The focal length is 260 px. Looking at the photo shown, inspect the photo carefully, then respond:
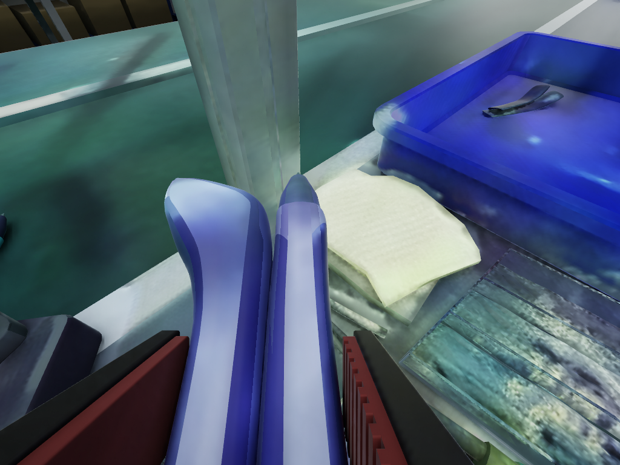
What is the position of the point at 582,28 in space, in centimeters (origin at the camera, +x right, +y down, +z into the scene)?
(73.8, -55.3, 70.4)

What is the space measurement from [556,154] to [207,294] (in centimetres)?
42.3

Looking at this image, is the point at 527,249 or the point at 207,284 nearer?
the point at 207,284

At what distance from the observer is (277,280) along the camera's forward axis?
75 millimetres

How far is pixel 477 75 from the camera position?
1.226 feet

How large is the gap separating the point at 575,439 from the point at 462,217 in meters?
0.168

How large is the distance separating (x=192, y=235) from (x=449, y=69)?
0.382 metres

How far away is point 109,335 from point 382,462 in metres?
0.212

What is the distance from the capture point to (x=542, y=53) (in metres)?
0.440

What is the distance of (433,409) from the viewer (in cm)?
14.2

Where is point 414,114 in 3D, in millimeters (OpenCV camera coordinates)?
(119, -135, 296)

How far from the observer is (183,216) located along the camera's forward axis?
85 millimetres

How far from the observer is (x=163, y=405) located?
53 mm

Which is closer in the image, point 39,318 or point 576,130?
point 39,318

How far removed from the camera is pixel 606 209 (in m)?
0.169

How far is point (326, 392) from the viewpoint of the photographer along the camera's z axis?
55 millimetres

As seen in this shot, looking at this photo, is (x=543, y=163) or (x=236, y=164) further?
(x=543, y=163)

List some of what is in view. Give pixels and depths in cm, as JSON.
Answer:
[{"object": "clear parts box", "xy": [517, 366], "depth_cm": 15.3}, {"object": "cream sheet", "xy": [354, 205], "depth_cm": 23.2}, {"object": "purple pen", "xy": [305, 421], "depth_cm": 5.1}, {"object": "thin grey strip", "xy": [369, 324], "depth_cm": 17.6}, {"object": "dark grey curved strips", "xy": [542, 88], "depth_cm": 39.8}]
